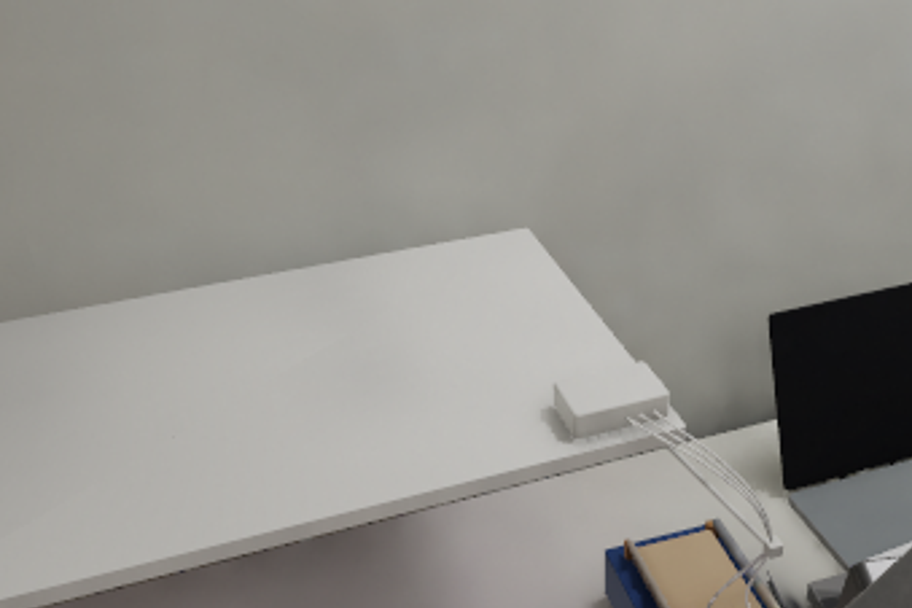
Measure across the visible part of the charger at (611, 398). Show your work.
Real size ≈ 11.5 cm
Edge pixels: (559, 411), (664, 387)
Size in the image = √((664 − 559)² + (411 − 387)²) = 108 px
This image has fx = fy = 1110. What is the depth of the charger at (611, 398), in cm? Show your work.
Distance = focal length × real size ÷ size in the image = 1110 × 11.5 ÷ 108 = 118.2 cm
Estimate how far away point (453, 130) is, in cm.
149.1
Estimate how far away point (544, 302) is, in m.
1.413
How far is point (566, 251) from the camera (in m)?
1.647
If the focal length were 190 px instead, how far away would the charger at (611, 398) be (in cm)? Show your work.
Distance = focal length × real size ÷ size in the image = 190 × 11.5 ÷ 108 = 20.2 cm
